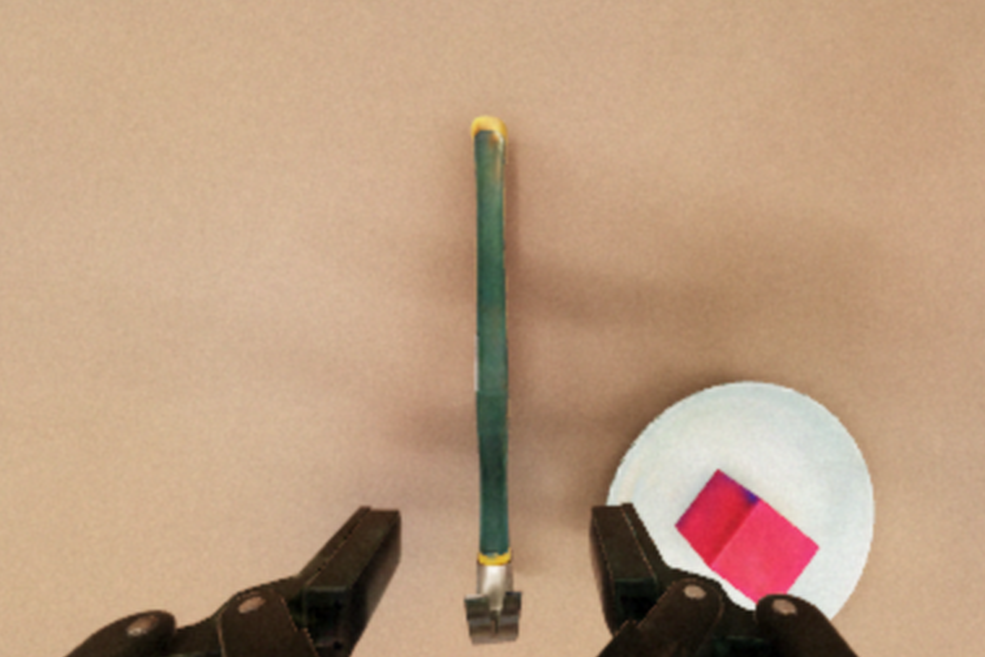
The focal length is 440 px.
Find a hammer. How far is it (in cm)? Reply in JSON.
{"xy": [485, 621], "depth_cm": 18.5}
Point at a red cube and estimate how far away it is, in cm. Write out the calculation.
Pixel: (741, 538)
Endpoints: (717, 575), (771, 506)
Size in pixels = sqrt((771 - 717)^2 + (575 - 506)^2) = 88 px
Real size ≈ 4.9 cm
Distance from the camera = focal length * real size / size in pixels = 440 * 4.9 / 88 = 24.5 cm
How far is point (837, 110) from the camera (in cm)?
29.7
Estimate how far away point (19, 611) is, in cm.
24.8
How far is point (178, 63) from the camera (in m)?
0.245
